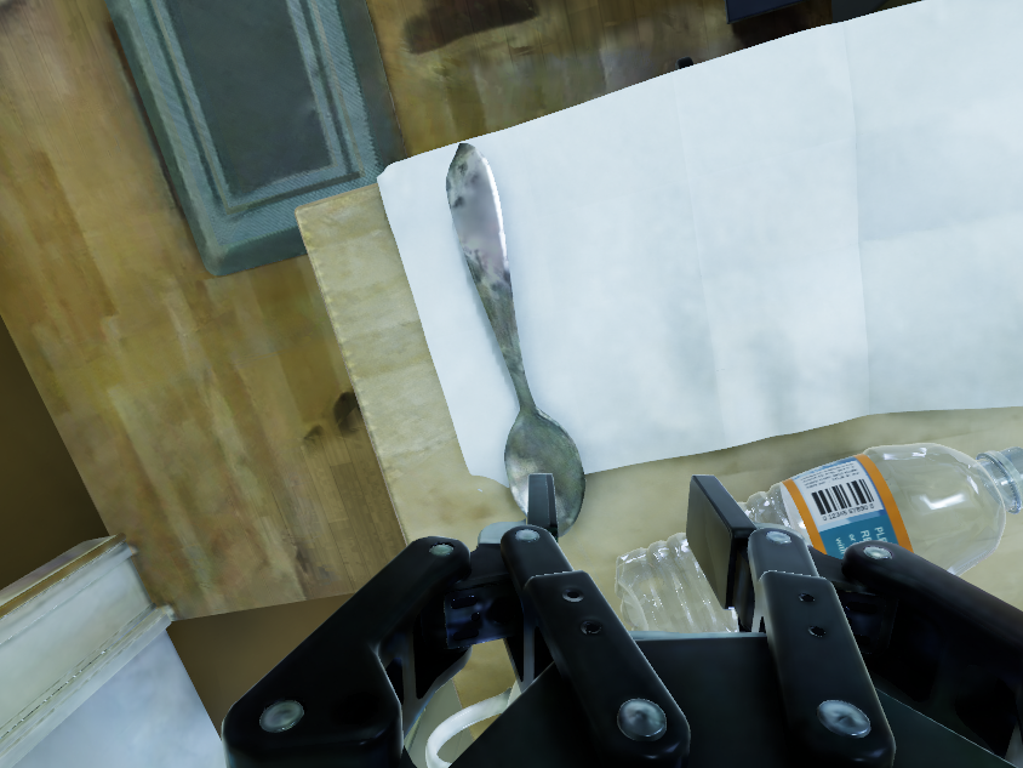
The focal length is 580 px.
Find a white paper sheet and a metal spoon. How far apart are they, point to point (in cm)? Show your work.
White paper sheet: at (898, 221), depth ≈ 25.6 cm
Metal spoon: at (492, 279), depth ≈ 27.9 cm
Gap in the image plane ≈ 18.0 cm
Depth gap = 27.9 − 25.6 = 2.3 cm
Distance = √(gap in the image plane² + depth gap²) = √(18.0² + 2.3²) = 18.1 cm
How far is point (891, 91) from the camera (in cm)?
23.9
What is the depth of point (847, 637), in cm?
8.9
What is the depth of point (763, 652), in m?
0.095
